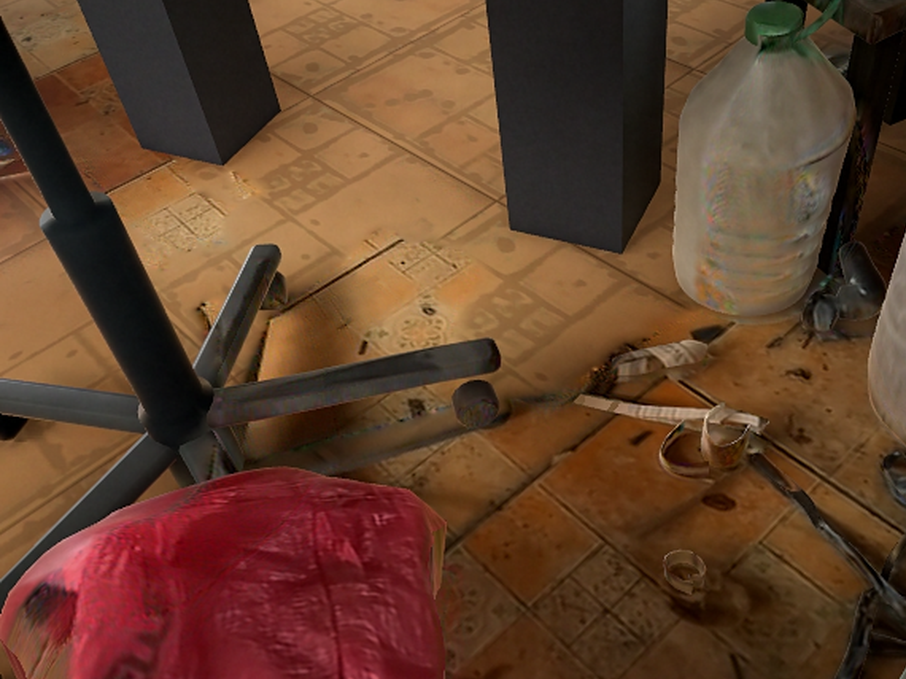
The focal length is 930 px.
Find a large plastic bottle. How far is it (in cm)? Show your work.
Pixel: (752, 188)
Opposite edges: (678, 123), (842, 167)
Size in pixels = √((842 − 678)² + (167 − 123)²) = 170 px
Physical size ≈ 15.2 cm
Distance = focal length × physical size / size in pixels = 930 × 15.2 / 170 = 83.2 cm
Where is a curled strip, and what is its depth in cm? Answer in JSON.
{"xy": [711, 450], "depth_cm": 83.7}
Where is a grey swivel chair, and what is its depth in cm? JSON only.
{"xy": [186, 404], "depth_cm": 76.6}
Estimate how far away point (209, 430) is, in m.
0.789
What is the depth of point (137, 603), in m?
0.533
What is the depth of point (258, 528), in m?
0.617
